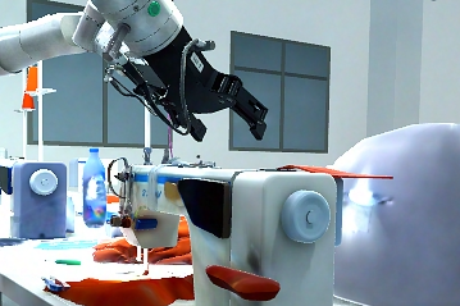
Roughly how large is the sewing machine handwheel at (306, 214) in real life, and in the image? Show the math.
Actual size ~ 6.7 cm
Edges: (306, 191), (306, 242)
Size in pixels = 242 - 191 = 51 px
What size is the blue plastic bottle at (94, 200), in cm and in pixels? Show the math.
Actual size ~ 24.9 cm
Edges: (94, 152), (94, 229)
Size in pixels = 229 - 152 = 77 px
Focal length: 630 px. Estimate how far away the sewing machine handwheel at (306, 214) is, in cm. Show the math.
Depth = focal length * actual size / size in pixels = 630 * 6.7 / 51 = 82.8 cm
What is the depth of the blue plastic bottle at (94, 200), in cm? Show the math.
Depth = focal length * actual size / size in pixels = 630 * 24.9 / 77 = 203.7 cm
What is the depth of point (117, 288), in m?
1.007
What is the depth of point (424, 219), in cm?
95.0
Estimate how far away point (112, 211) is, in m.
2.778
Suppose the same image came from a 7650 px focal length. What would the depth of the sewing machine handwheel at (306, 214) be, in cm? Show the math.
Depth = focal length * actual size / size in pixels = 7650 * 6.7 / 51 = 1005.0 cm
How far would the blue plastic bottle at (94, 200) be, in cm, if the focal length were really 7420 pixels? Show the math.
Depth = focal length * actual size / size in pixels = 7420 * 24.9 / 77 = 2399.5 cm
